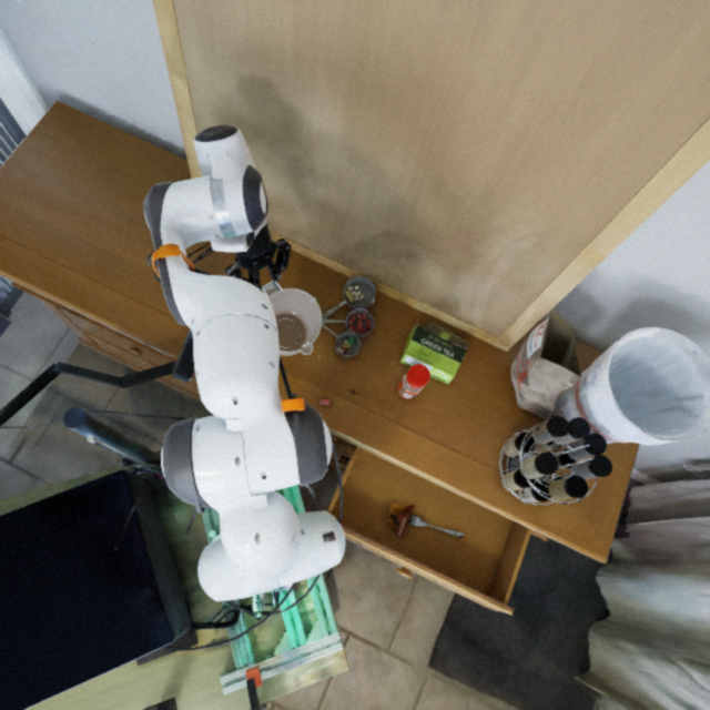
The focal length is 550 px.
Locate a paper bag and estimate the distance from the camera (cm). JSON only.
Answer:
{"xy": [556, 357], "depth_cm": 132.2}

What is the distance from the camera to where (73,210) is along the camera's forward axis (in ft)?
4.684

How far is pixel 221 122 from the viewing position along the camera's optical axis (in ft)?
3.733

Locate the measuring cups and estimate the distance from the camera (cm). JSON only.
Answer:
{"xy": [366, 301], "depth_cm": 142.6}

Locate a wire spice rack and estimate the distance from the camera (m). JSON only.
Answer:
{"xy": [510, 467], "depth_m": 1.332}

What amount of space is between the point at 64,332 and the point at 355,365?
145.8cm

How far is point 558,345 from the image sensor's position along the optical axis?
4.158 feet

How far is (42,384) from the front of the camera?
119.7cm

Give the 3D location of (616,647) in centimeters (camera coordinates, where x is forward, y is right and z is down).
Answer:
(180.7, 86.3, 96.5)

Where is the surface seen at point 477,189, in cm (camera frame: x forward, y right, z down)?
(99.2, 22.2, -30.0)

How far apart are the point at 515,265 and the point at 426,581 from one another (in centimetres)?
141.4

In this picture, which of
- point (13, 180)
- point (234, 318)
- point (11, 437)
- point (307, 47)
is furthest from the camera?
point (11, 437)

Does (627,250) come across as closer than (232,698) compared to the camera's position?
Yes

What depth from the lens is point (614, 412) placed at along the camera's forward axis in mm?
1082

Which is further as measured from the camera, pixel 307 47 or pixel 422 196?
pixel 422 196

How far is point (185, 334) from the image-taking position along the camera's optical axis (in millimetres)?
1357

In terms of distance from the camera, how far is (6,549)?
1.094 meters

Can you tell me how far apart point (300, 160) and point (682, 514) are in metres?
1.654

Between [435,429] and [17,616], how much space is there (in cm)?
95.6

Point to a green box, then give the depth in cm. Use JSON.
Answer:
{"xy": [430, 350], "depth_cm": 133.9}

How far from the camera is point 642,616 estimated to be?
182.1 centimetres
